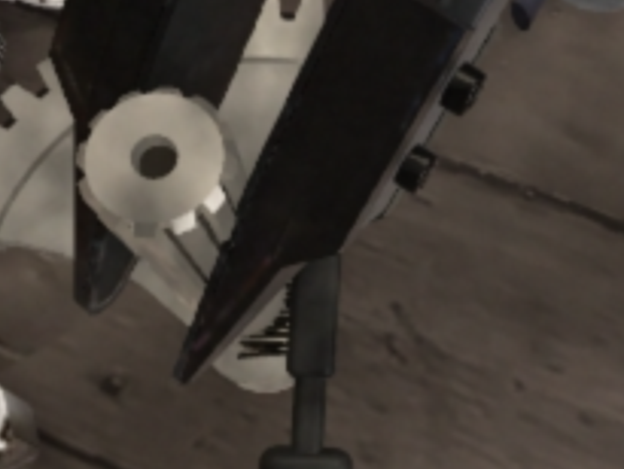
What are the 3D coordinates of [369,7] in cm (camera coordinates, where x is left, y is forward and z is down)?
(-0.5, 7.1, -2.1)

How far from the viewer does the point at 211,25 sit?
0.289 feet

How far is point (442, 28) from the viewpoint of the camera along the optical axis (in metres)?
0.069

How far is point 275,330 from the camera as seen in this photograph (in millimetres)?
134

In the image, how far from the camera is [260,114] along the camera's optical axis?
0.176 metres

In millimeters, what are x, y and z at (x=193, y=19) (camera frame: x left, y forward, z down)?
(13, 84, -23)

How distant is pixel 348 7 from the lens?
7.2 centimetres

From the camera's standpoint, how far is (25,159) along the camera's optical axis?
0.554ft

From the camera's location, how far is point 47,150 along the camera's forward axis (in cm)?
17.0

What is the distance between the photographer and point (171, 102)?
0.258 ft

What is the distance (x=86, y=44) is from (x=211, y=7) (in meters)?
0.014

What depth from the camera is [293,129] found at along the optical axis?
0.077 m

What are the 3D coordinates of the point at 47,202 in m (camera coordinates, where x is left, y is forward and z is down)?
(0.058, 0.170, -0.007)
